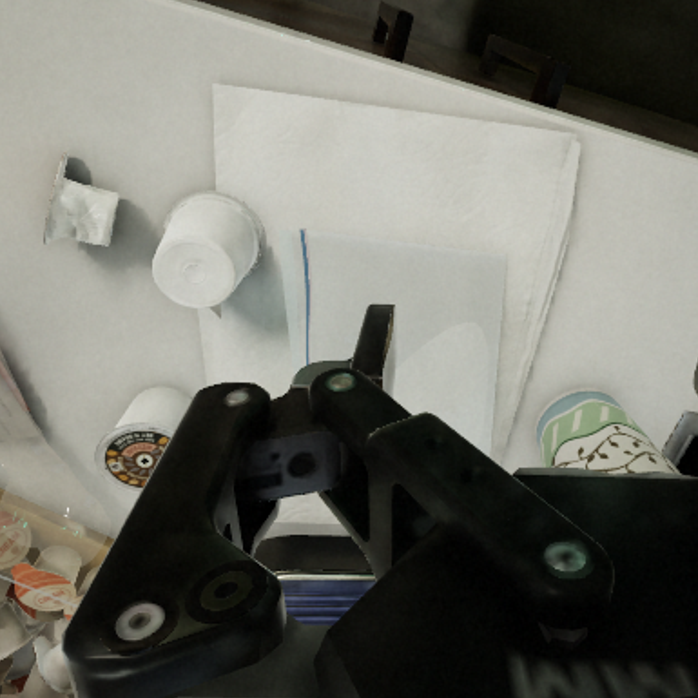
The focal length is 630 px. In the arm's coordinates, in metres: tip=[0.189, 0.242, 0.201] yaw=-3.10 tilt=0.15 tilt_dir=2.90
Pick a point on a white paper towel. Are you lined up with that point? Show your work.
White paper towel: at (349, 184)
Where the gripper would land: (446, 168)
Gap right in the picture ~ -0.049 m
Gap up in the picture ~ -0.008 m
Picture right, in the arm's axes = (cos(yaw), sin(yaw)) = (cos(-3.10), sin(-3.10)) = (-0.999, -0.042)
Picture up, in the arm's axes = (-sin(yaw), cos(yaw)) = (0.042, -0.999)
Move = gap right * picture right + gap up * picture up = -0.049 * (-0.999, -0.042) + (-0.008) * (0.042, -0.999) = (0.049, 0.010) m
Goal = tip + move = (0.189, 0.242) + (0.049, 0.010) = (0.238, 0.252) m
Length of the move = sqrt(0.049**2 + 0.010**2) = 0.050 m
Lined up (within 0.02 m)? 0.050 >= 0.02, so no
